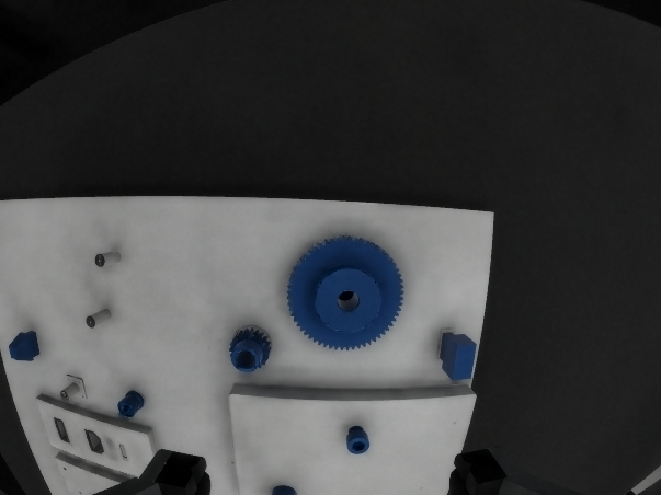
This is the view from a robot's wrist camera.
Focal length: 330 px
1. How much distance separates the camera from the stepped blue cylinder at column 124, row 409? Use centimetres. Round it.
17 cm
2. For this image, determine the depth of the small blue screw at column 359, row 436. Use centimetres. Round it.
16 cm
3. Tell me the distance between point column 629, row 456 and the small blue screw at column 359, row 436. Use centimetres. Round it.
39 cm
